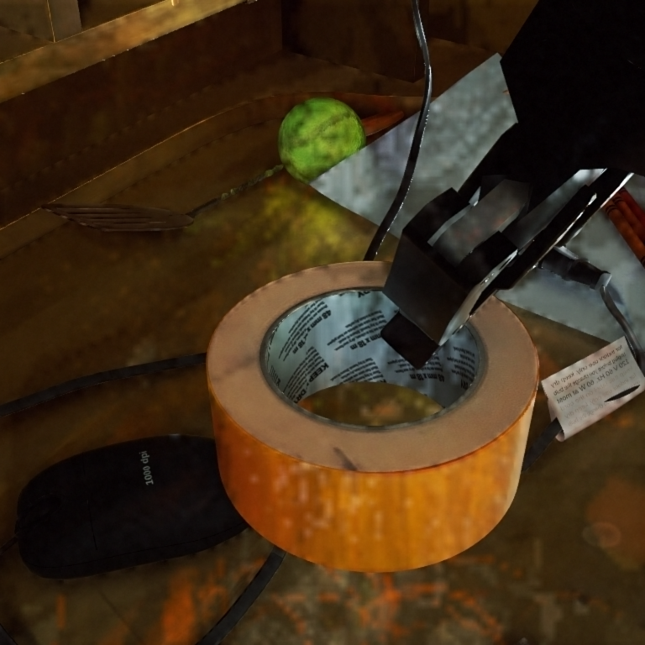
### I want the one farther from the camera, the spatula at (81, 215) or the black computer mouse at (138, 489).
The spatula is deeper.

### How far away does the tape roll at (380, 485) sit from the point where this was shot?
I'd say 25.9 centimetres.

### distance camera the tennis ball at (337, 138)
Looks like 58.2 centimetres.

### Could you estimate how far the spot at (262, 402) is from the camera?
The camera is 28.2 centimetres from the spot at (262, 402).

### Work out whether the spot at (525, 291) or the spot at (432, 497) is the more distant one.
The farther one is the spot at (525, 291).

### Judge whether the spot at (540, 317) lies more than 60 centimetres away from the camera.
No.

